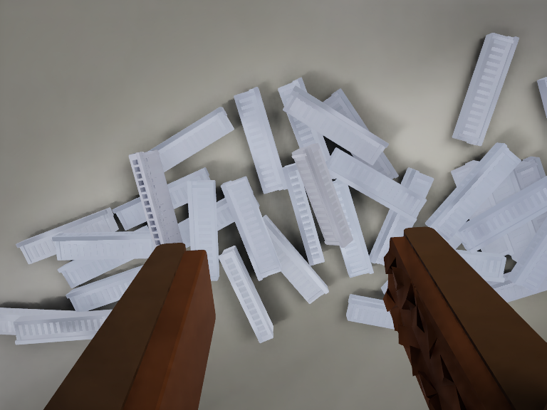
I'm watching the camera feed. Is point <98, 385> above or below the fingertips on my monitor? below
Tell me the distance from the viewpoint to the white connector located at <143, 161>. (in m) 0.126
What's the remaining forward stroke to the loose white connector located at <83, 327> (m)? 0.058
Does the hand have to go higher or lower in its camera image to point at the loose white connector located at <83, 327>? down
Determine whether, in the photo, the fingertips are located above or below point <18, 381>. above
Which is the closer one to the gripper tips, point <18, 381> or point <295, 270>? point <295, 270>
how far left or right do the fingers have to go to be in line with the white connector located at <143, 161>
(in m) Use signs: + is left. 0.040
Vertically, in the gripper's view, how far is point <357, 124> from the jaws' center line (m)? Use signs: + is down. -0.009
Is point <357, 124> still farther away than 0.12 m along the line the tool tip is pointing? no
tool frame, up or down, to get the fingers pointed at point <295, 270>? down
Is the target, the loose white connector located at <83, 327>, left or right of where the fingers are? left
